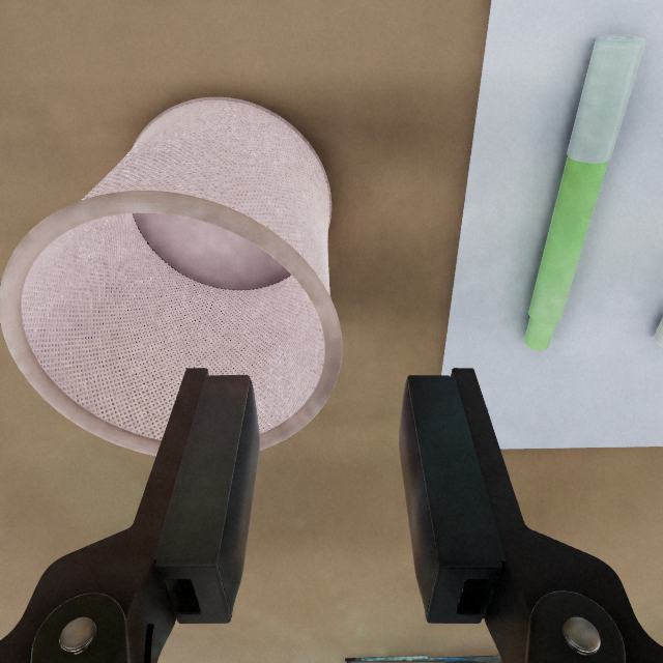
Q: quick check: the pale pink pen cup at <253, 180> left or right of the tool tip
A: Left, I think.
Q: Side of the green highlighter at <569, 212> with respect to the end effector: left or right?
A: For the green highlighter at <569, 212>, it's right.
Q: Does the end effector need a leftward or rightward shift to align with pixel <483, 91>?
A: It's right for pixel <483, 91>.
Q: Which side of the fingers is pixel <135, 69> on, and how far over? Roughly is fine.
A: Probably 7 cm to the left.
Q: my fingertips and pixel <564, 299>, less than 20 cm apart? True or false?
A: true
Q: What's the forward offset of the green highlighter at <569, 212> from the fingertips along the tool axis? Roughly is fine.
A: Roughly 10 cm.
